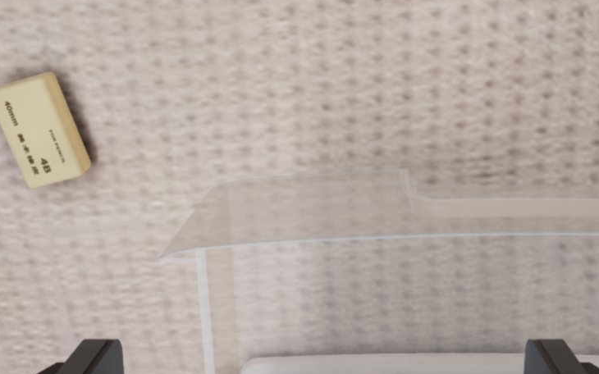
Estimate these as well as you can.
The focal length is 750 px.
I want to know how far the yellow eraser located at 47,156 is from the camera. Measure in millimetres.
Depth: 312 mm.
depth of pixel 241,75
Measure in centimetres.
That's 31.1 cm.
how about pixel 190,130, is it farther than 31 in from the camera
no
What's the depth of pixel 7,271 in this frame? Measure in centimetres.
35.0 cm or so.
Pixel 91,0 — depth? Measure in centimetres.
Around 30.5 cm.
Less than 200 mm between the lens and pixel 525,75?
no
